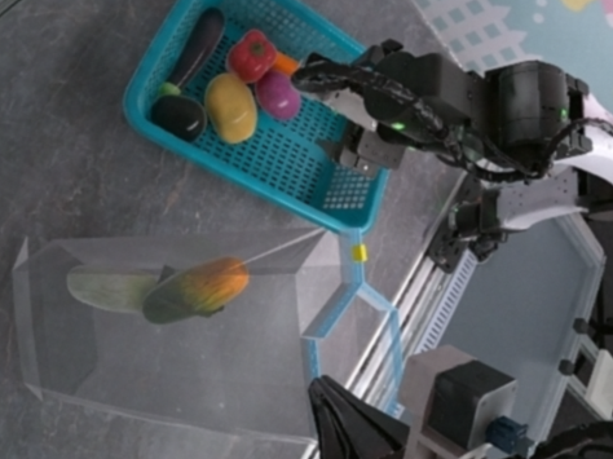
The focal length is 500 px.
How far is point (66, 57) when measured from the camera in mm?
561

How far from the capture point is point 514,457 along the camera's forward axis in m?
0.192

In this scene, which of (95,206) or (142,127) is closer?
(142,127)

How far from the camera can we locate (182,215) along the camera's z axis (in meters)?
0.635

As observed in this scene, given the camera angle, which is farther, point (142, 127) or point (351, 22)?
point (351, 22)

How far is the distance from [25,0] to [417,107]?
0.538m

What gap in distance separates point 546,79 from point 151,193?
0.478 metres

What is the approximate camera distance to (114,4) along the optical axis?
0.592 m

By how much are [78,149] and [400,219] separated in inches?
20.13

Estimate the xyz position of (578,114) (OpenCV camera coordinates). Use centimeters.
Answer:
(22.3, -9.3, 35.7)

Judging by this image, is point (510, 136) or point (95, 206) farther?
point (95, 206)

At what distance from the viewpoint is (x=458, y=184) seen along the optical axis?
0.894 metres

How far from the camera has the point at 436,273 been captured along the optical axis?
0.849m

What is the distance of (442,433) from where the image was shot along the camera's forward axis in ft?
0.665

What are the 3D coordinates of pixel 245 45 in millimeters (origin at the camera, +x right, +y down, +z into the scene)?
(-86, -234, 612)

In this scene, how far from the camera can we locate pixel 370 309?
2.532 feet

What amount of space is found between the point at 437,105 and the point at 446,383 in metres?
0.212
